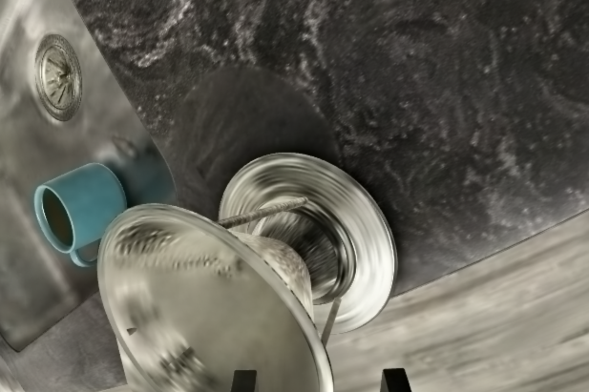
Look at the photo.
Operator: How far is the coffee dripper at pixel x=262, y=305 from my fingertips?
Robot: about 8 cm
Operator: Compute the distance from the fingertips to the spot at pixel x=575, y=60.
Robot: about 15 cm
Operator: Is the teal mug at x=97, y=200 still farther away than 50 cm along the line the tool tip is pointing?
Robot: no
Operator: Compared with the jaws, is the teal mug at x=97, y=200 on the left or the right?
Robot: left
Operator: sideways and vertical correction to aim the gripper at the spot at pixel x=473, y=84?
Robot: right by 6 cm; up by 10 cm
